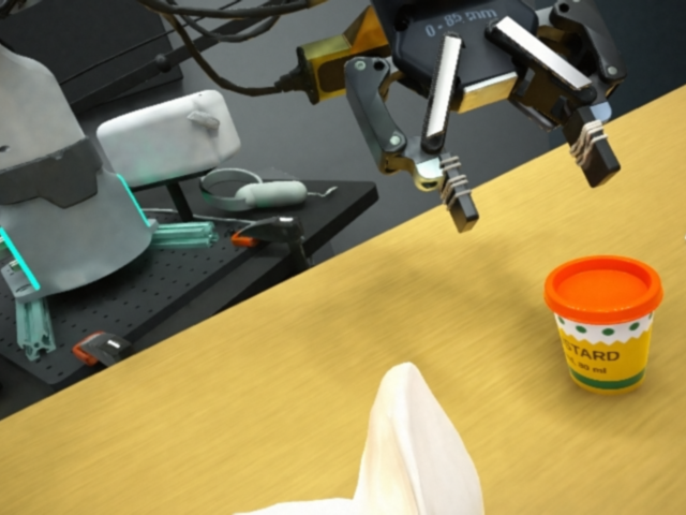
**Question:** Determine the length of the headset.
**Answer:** About 0.18 m

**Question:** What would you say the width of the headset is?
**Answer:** About 0.10 m

